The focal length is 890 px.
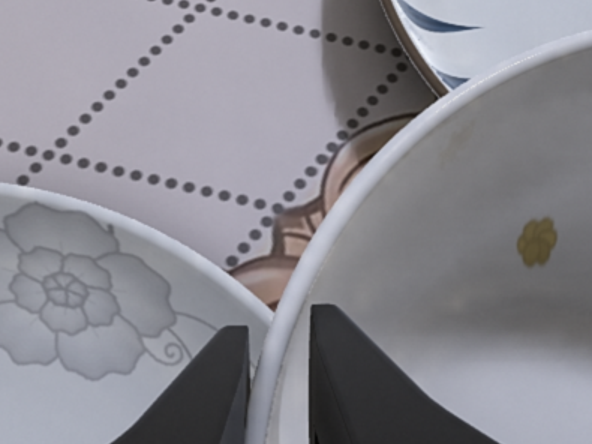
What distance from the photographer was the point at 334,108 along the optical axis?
0.252m

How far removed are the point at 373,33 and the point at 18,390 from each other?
0.467ft

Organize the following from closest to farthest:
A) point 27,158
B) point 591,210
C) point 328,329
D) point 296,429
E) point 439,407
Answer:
point 439,407
point 328,329
point 296,429
point 591,210
point 27,158

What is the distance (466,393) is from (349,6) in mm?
158

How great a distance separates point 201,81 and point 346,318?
173mm

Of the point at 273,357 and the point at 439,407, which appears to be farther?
the point at 273,357

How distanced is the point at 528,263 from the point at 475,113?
0.045m

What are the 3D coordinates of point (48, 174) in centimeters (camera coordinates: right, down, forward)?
(-6.6, -1.3, 23.7)

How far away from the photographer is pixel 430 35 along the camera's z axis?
0.809 ft

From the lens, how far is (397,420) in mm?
61

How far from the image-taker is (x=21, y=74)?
0.249 m

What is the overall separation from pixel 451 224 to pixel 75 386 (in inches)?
4.30

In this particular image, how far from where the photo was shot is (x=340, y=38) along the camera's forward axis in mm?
262

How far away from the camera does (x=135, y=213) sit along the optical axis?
23.4 cm

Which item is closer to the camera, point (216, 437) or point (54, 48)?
point (216, 437)

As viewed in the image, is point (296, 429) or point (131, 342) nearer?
point (296, 429)

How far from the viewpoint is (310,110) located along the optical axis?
251 mm

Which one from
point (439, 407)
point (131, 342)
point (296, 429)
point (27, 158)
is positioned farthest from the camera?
point (27, 158)

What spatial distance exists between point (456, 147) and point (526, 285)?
1.55 inches

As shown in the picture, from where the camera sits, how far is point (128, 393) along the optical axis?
20.2 cm

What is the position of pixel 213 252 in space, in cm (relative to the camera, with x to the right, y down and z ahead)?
(-2.2, 0.8, 23.1)

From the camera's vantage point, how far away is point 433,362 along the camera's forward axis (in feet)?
0.457

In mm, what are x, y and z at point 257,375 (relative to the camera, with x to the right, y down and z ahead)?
(-4, 15, 88)
